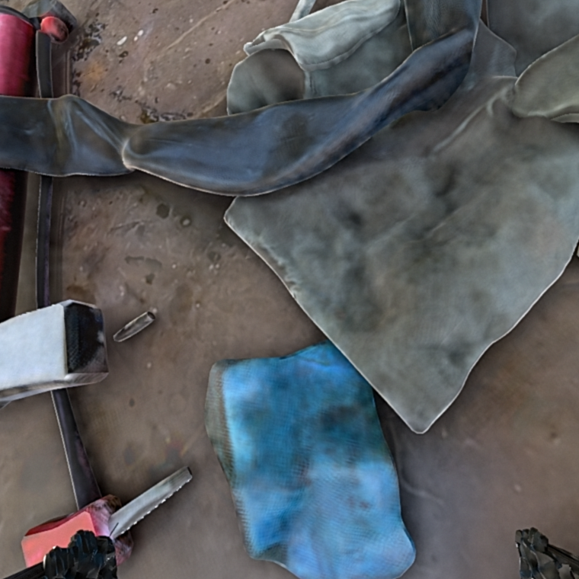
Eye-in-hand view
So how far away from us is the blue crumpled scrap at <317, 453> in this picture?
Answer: ~13.5 cm
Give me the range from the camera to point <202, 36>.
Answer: ~23.1 cm
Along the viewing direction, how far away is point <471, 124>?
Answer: ~12.6 cm
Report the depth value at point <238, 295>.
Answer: ~18.3 cm
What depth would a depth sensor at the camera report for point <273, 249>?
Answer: ~16.4 cm
